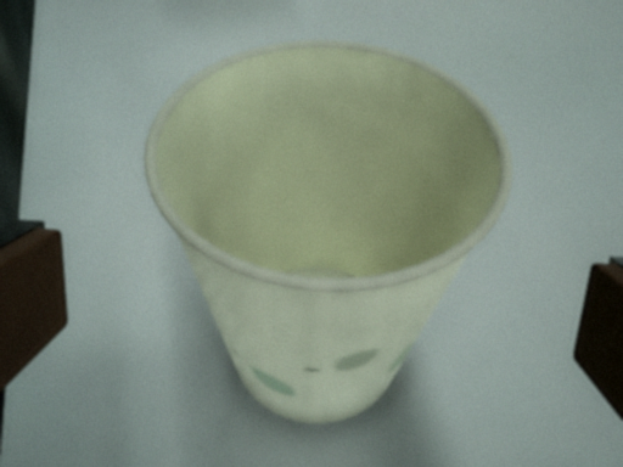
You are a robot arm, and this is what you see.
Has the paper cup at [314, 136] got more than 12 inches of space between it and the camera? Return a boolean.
False
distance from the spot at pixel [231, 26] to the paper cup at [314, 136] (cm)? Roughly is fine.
17 centimetres.
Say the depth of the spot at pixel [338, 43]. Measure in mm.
142 millimetres.
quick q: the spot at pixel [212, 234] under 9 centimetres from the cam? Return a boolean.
False
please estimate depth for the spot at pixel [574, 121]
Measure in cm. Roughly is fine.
26 centimetres.
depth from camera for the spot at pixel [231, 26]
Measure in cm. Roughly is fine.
30 centimetres.
